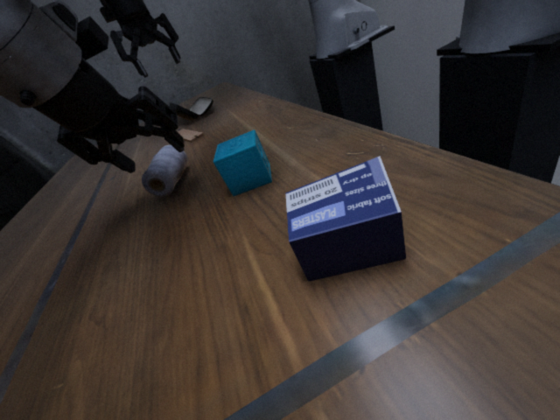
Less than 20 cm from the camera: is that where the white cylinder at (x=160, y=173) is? no
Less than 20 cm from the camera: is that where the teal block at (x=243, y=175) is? no
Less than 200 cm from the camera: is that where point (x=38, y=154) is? yes
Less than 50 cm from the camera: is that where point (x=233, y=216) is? yes
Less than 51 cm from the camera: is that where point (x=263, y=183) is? yes
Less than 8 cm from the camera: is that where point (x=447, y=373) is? no
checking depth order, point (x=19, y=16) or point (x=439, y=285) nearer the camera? point (x=439, y=285)
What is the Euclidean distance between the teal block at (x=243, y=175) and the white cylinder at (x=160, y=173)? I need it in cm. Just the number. 15.4
